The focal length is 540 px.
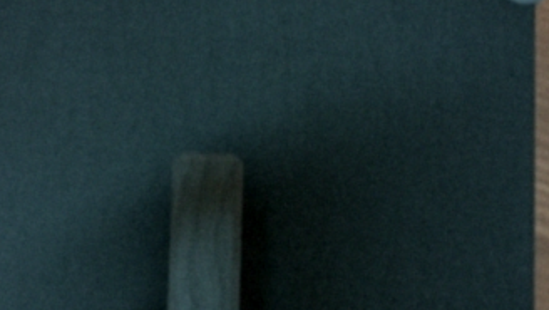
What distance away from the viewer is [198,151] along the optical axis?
0.383 ft

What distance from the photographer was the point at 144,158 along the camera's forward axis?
0.378 ft

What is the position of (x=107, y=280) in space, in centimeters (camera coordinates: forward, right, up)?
(11.1, -3.6, -2.7)

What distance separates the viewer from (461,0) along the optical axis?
0.128 meters

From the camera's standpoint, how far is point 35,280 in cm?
10.9

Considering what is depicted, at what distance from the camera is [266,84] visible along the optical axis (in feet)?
0.395

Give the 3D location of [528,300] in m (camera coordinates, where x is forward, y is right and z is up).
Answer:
(0.120, 0.053, -0.031)

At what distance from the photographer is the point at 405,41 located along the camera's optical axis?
0.125 meters

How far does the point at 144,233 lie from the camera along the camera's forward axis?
0.371ft

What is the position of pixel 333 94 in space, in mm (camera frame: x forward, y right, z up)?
(122, 12, 13)

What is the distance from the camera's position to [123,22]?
11.9cm

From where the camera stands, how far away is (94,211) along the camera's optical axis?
0.113m
